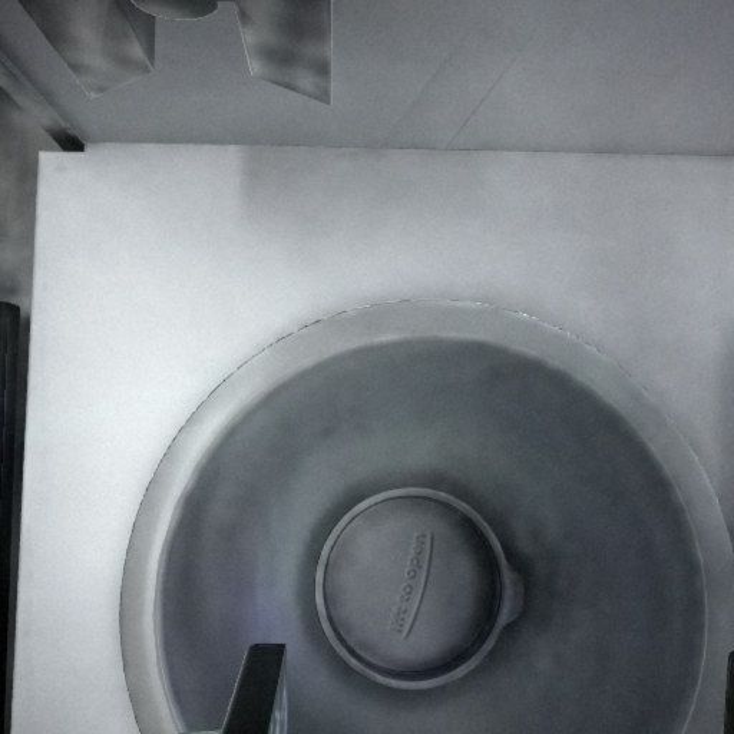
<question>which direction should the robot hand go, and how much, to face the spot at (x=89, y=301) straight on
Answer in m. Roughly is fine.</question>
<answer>0.10 m to the left and 0.08 m up should do it.</answer>
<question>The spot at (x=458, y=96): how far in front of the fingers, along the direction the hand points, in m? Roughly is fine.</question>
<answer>0.03 m more.</answer>
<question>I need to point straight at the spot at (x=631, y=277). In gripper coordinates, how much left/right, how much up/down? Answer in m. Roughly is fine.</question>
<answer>In the gripper's own frame, pointing the fingers straight at the spot at (x=631, y=277) calls for a shift of 0.05 m to the right and 0.08 m up.</answer>
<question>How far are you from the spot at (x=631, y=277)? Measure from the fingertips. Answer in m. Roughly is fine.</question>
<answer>I'd put it at 0.11 m.</answer>
